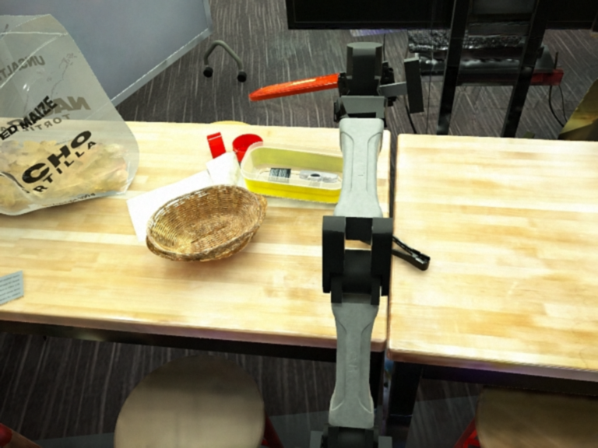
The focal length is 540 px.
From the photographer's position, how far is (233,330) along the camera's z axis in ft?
3.169

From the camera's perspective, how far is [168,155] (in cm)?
131.1

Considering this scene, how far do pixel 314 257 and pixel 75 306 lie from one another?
1.534ft

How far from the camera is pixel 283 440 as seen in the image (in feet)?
5.830

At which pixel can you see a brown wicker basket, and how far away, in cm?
[179, 247], 106.3 cm

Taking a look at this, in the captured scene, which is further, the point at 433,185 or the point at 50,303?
the point at 433,185

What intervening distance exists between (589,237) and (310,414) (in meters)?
1.128

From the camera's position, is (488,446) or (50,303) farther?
(488,446)

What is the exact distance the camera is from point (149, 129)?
1.386 m

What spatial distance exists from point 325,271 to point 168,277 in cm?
45.1

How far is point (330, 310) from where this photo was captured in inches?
38.55

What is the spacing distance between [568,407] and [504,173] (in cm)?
51.8

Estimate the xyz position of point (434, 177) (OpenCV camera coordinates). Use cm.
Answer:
(30.2, -10.4, 119.8)

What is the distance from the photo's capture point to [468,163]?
122.2 cm

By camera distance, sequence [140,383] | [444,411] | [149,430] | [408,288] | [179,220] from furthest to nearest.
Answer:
[444,411] → [140,383] → [149,430] → [179,220] → [408,288]

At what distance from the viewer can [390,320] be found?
3.147 ft

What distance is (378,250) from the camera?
2.256 feet

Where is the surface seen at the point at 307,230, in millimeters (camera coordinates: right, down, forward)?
(19, 14, 1115)
